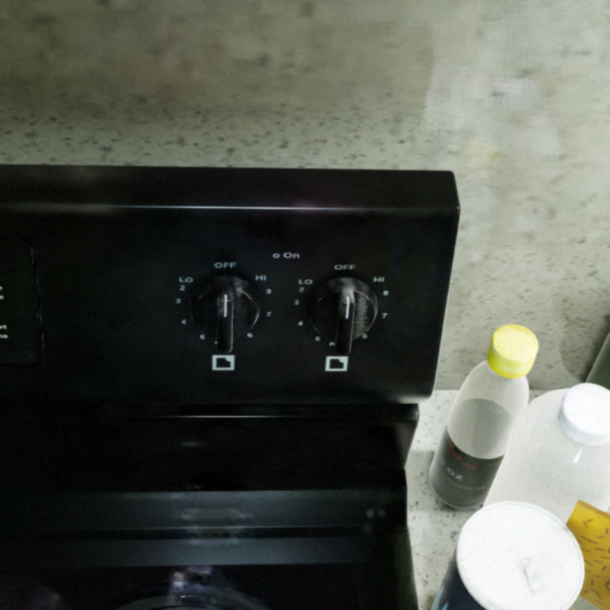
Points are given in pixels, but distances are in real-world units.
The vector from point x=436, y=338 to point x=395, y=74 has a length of 7 inches.
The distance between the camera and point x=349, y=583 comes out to 34 inches.
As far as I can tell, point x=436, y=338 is 30 inches from the camera.
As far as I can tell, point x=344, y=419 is 33 inches from the camera.
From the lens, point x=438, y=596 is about 33 inches away.
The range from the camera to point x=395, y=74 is 29 inches.
